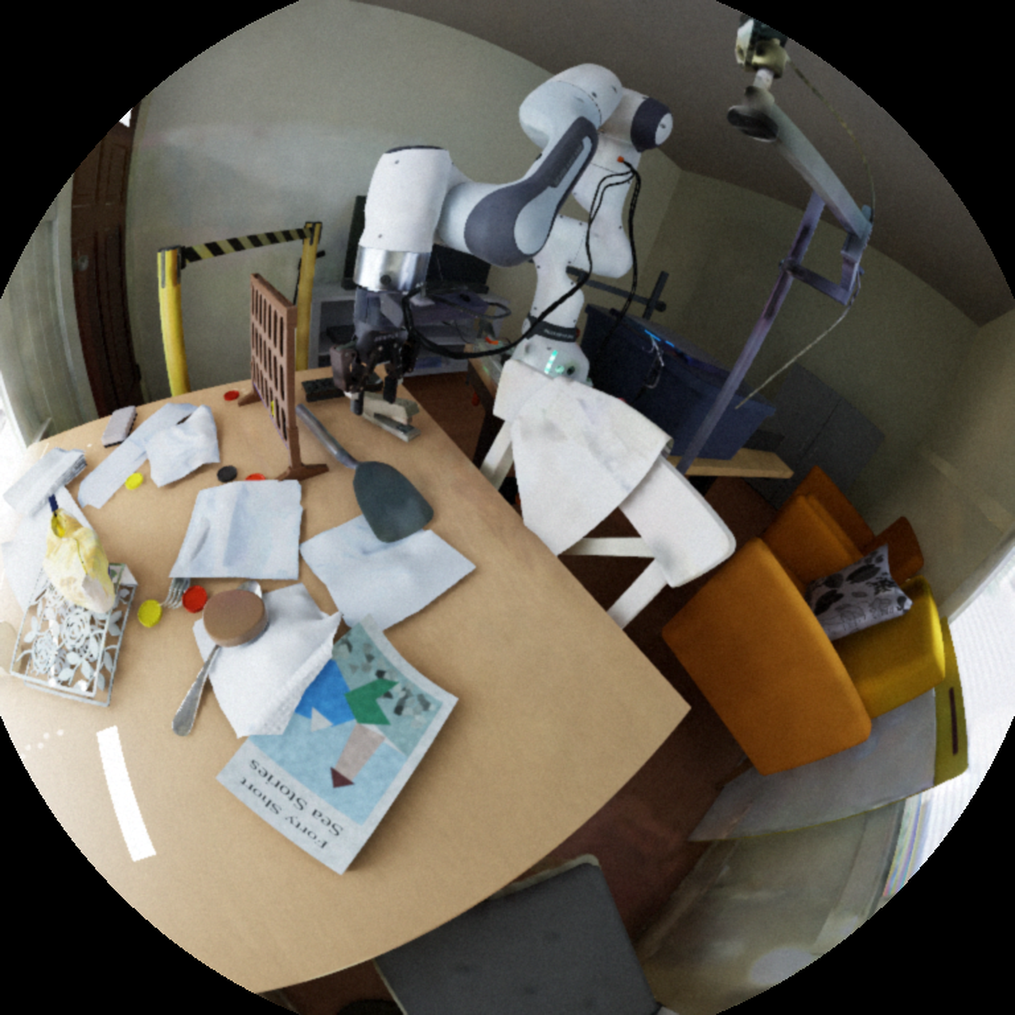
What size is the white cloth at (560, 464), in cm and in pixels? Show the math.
True size ≈ 20.7 cm
Edge pixels: (520, 504), (625, 402)
Size in the image = √((625 − 520)² + (504 − 402)²) = 146 px
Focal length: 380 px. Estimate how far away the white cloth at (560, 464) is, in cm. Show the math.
Depth = focal length × true size / size in the image = 380 × 20.7 / 146 = 53.9 cm
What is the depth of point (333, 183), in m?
1.362
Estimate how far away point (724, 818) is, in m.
0.749
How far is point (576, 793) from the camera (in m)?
0.288
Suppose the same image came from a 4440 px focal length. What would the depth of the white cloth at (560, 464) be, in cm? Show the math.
Depth = focal length × true size / size in the image = 4440 × 20.7 / 146 = 629.5 cm
